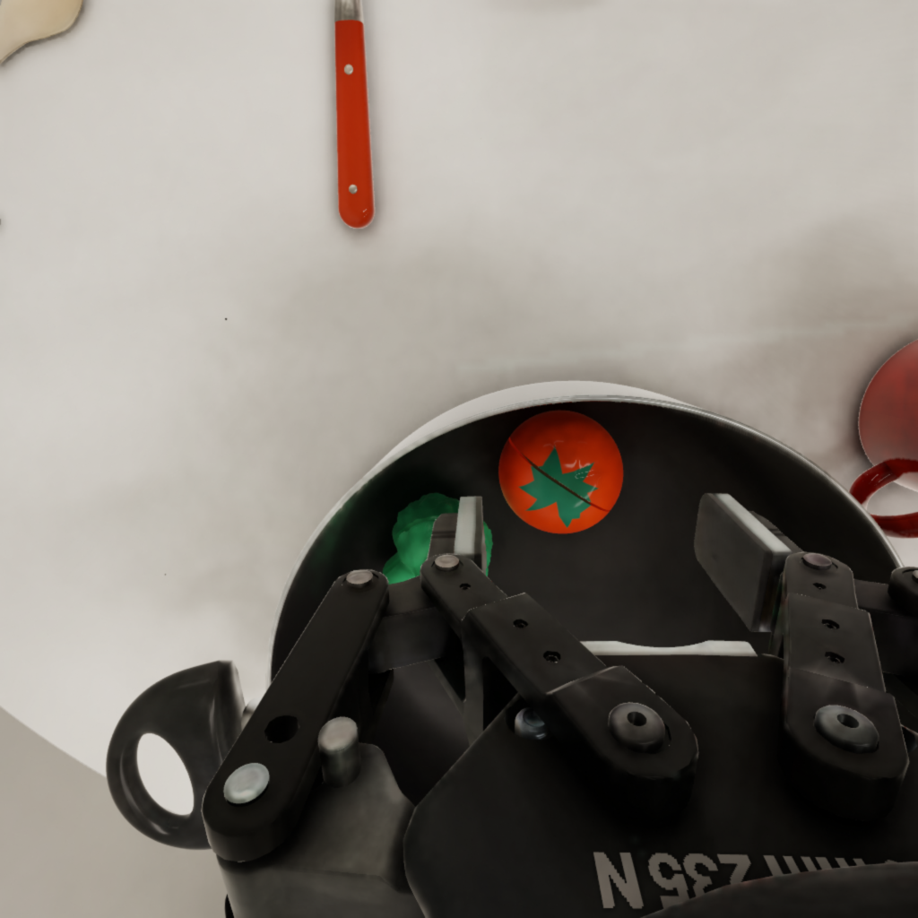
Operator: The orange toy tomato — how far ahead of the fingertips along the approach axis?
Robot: 7.2 centimetres
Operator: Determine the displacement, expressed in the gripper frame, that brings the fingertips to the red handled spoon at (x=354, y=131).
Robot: Left 9.2 centimetres / up 13.0 centimetres / forward 13.4 centimetres
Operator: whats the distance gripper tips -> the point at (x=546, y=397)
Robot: 4.0 centimetres
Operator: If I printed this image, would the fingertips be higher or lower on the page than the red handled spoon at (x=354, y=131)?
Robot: Lower
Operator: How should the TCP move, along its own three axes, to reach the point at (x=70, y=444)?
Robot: Left 26.5 centimetres / down 2.5 centimetres / forward 13.4 centimetres
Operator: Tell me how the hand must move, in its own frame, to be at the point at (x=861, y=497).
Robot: Right 14.9 centimetres / down 3.1 centimetres / forward 8.8 centimetres
